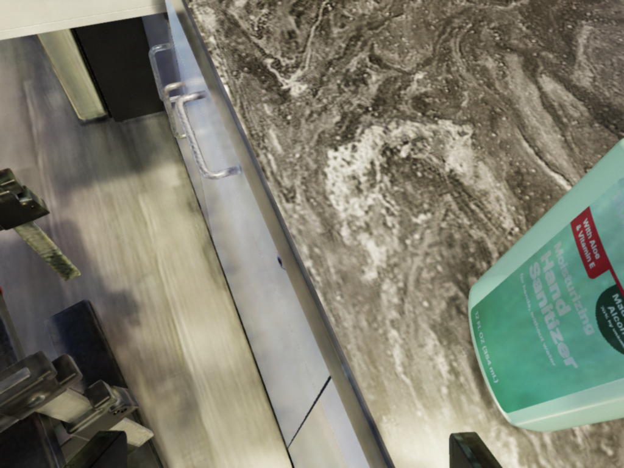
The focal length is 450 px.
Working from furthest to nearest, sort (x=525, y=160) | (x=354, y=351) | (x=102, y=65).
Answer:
(x=102, y=65), (x=525, y=160), (x=354, y=351)

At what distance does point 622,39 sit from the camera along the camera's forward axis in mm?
356

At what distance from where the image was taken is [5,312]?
28.1 centimetres

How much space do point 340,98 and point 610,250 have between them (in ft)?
0.675

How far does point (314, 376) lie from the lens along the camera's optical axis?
38.8cm

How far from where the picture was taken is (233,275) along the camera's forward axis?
861mm

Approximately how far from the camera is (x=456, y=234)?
256mm

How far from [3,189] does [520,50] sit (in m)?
0.409

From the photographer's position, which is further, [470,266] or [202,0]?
[202,0]

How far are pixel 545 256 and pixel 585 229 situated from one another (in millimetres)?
23

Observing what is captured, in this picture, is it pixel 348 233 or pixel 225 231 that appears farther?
pixel 225 231

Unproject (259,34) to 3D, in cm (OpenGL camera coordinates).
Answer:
(-3.7, 14.2, -32.3)

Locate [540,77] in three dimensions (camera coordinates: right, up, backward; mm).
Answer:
(164, 113, -326)

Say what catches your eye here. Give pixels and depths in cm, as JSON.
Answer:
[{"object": "cabinet door", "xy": [275, 372], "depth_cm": 67.9}]

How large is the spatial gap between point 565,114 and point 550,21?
0.332 ft

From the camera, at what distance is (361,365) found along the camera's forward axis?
0.216 m

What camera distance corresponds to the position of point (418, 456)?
199mm

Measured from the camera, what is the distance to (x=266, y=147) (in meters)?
0.275
